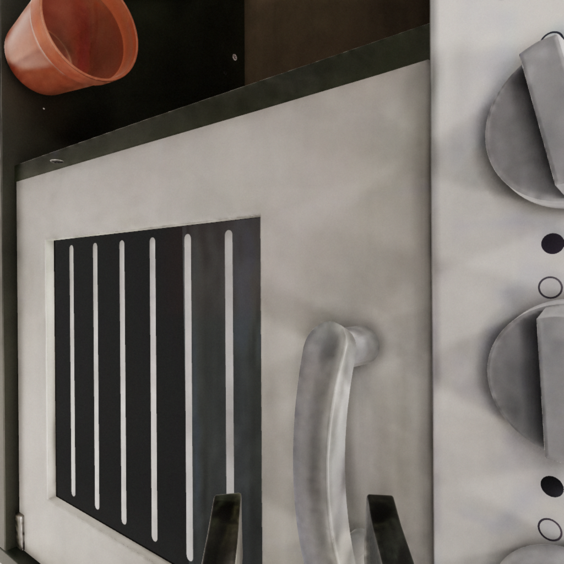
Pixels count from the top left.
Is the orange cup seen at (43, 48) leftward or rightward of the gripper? left
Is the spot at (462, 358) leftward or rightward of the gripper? right
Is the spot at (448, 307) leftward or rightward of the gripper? right
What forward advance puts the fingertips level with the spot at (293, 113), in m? 0.101m
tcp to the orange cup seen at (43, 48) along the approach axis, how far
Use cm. 24.4cm
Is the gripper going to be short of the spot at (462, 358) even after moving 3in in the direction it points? nope
